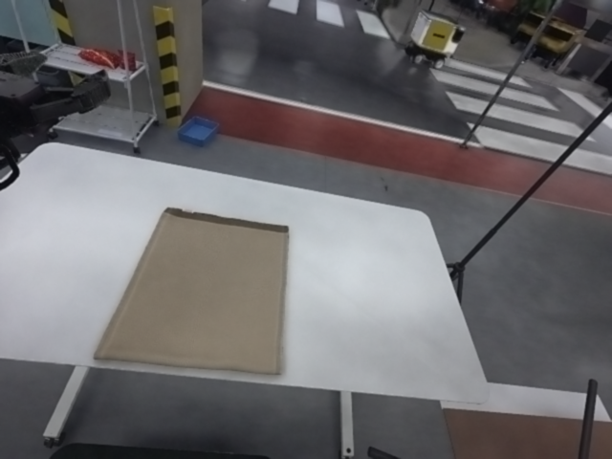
what depth is the blue bin at 202,142 at
No need to be exact. Say it as you would aloud. two hundred thirty-two centimetres
Give the range difference of the dark grey pole at 589,423 relative to the flat brown rectangle at 177,316. No need to be exact. Say it as you would aloud. twenty-nine centimetres
Next, the distance between the dark grey pole at 589,423 and the rack at 117,128. No need to be exact. Say it as you would aloud. two hundred eighty centimetres
Of the rack at 117,128 and point 36,110, which has the smaller depth? point 36,110
